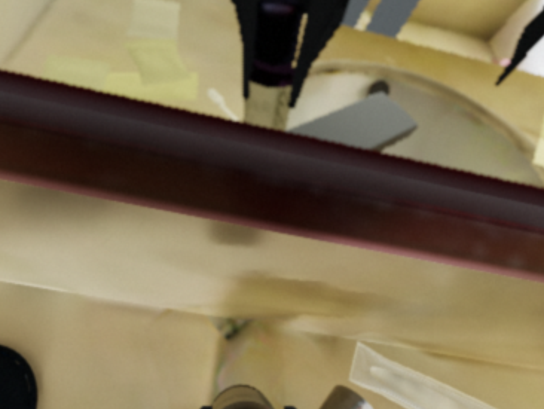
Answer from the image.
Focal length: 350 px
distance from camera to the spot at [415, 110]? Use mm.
About 94 millimeters from the camera.
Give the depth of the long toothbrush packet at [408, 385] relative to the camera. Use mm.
Its depth is about 312 millimeters.
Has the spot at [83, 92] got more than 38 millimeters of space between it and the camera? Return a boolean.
True
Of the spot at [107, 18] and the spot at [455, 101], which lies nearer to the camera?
It's the spot at [107, 18].
